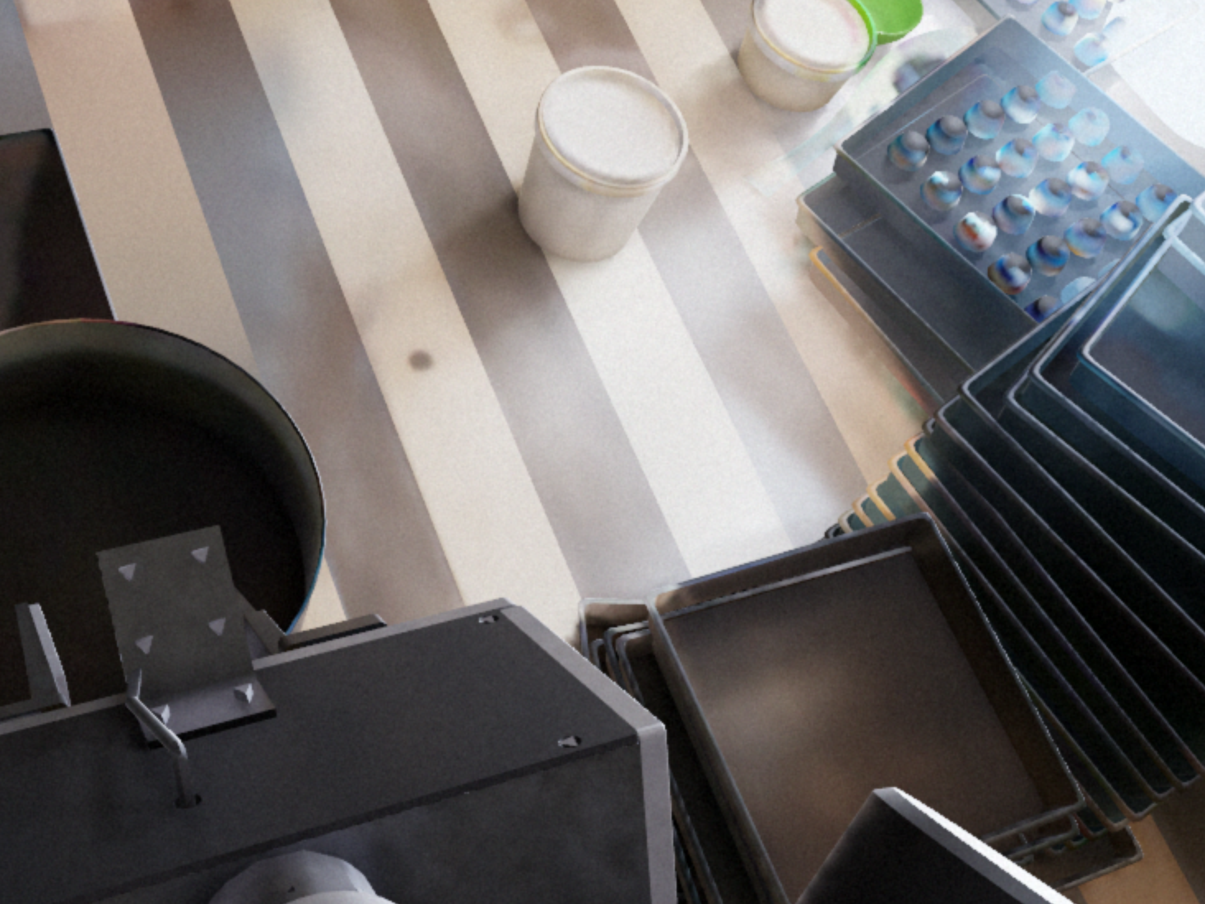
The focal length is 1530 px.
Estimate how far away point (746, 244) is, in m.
2.049
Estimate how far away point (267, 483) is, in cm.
56.6
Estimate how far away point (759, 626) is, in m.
1.537
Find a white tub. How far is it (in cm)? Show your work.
Location: (595, 130)
Edge pixels: (533, 240), (647, 80)
Span in pixels = √((647 − 533)² + (240 − 80)²) = 196 px
Physical span ≈ 24.2 cm
Depth = focal length × physical span ÷ span in pixels = 1530 × 24.2 ÷ 196 = 188.9 cm
